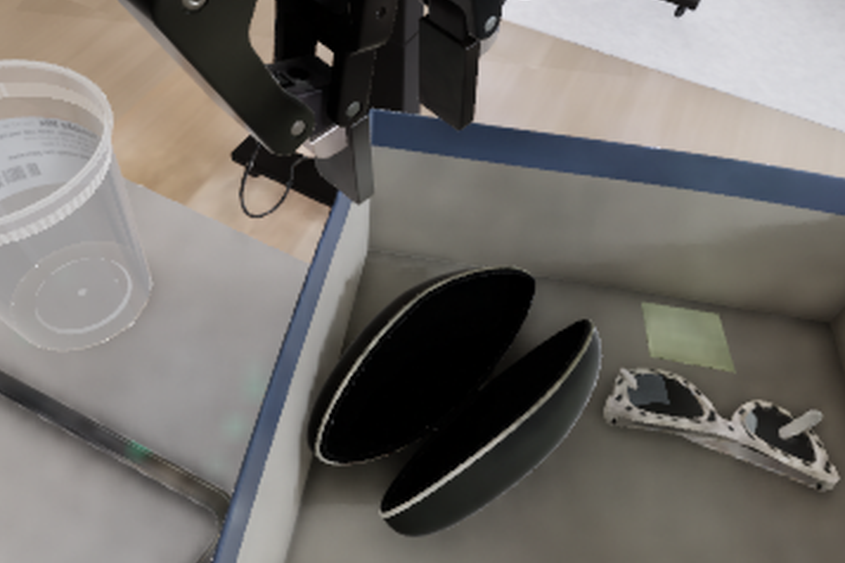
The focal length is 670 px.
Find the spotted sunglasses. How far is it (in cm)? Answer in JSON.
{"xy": [798, 455], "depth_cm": 34.9}
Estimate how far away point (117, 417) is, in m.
0.384
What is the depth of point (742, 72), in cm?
158.7
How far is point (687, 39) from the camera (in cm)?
164.8
